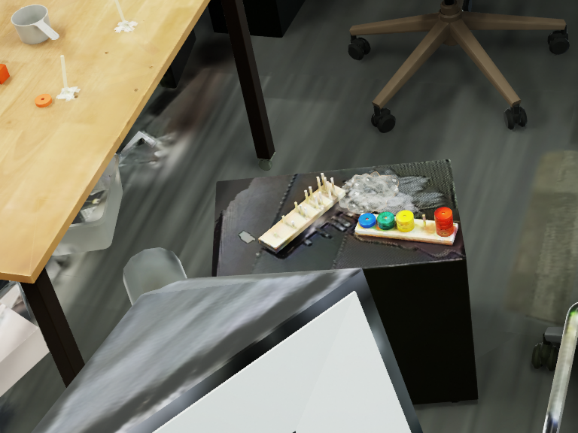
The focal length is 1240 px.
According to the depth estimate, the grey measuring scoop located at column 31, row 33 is 2.8 m from the camera.
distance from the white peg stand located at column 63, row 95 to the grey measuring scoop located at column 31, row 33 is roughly 0.2 m
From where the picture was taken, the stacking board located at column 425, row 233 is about 2.5 m away.
